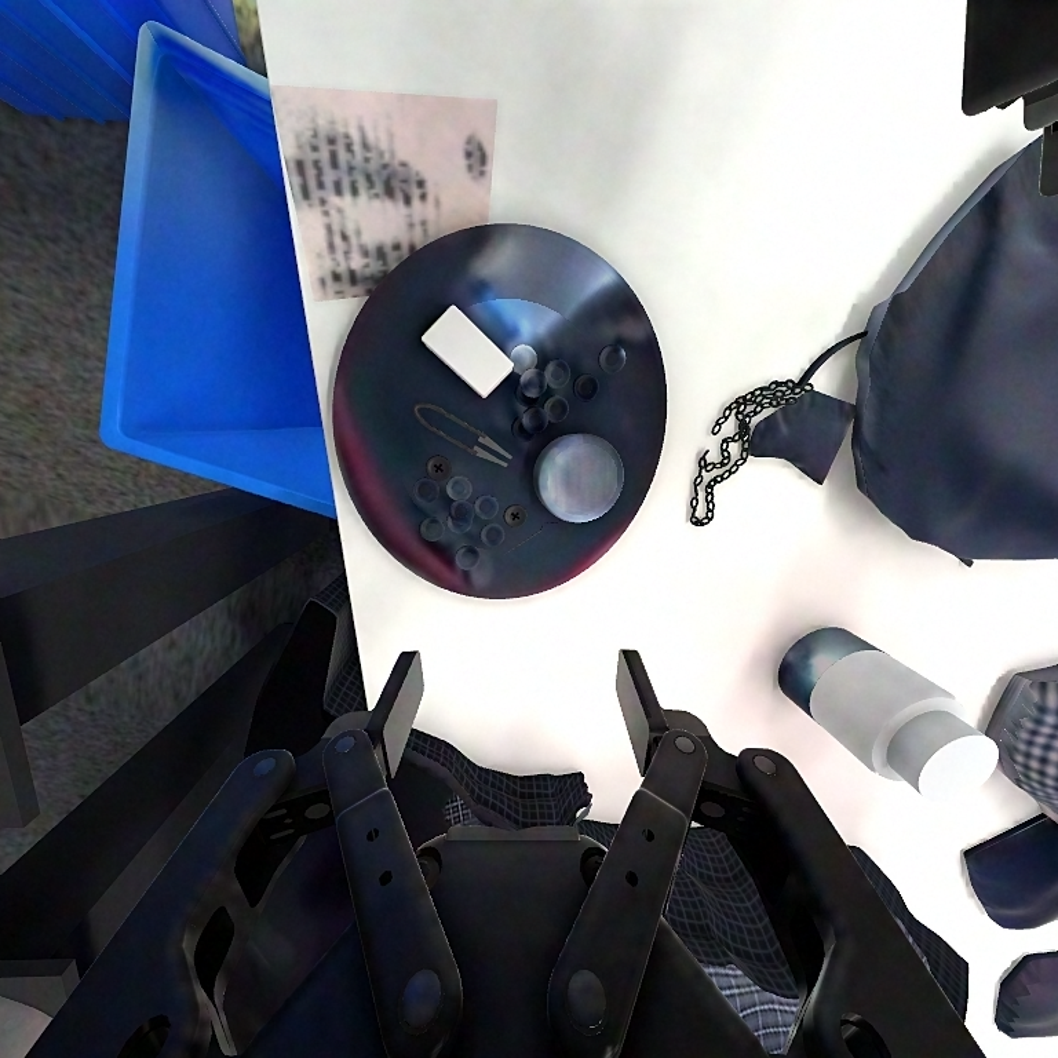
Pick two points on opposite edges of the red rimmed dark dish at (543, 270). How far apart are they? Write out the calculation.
Real span ≈ 25.8 cm
Opposite edges: (499, 223), (499, 599)
Apparent span = 599 − 223 = 376 px
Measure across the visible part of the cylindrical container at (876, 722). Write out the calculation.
Real span ≈ 8.3 cm
Opposite edges: (859, 760), (915, 671)
Apparent span = √((915 − 859)² + (760 − 671)²) = 105 px
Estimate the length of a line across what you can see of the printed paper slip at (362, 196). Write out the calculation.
Real span ≈ 12.1 cm
Opposite edges: (292, 192), (488, 205)
Apparent span = √((488 − 292)² + (205 − 192)²) = 196 px
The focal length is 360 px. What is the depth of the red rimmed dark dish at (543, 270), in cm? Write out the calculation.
Depth = focal length × real span ÷ apparent span = 360 × 25.8 ÷ 376 = 24.7 cm
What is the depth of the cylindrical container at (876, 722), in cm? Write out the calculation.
Depth = focal length × real span ÷ apparent span = 360 × 8.3 ÷ 105 = 28.5 cm
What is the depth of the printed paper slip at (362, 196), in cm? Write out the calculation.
Depth = focal length × real span ÷ apparent span = 360 × 12.1 ÷ 196 = 22.2 cm
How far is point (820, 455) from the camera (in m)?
0.294
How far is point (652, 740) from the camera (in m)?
0.108
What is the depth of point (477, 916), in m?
0.068
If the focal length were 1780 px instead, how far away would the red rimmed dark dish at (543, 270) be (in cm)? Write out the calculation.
Depth = focal length × real span ÷ apparent span = 1780 × 25.8 ÷ 376 = 122.1 cm
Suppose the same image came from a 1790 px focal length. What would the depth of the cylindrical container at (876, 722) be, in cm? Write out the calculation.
Depth = focal length × real span ÷ apparent span = 1790 × 8.3 ÷ 105 = 141.5 cm
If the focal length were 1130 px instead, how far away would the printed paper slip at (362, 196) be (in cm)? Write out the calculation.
Depth = focal length × real span ÷ apparent span = 1130 × 12.1 ÷ 196 = 69.8 cm
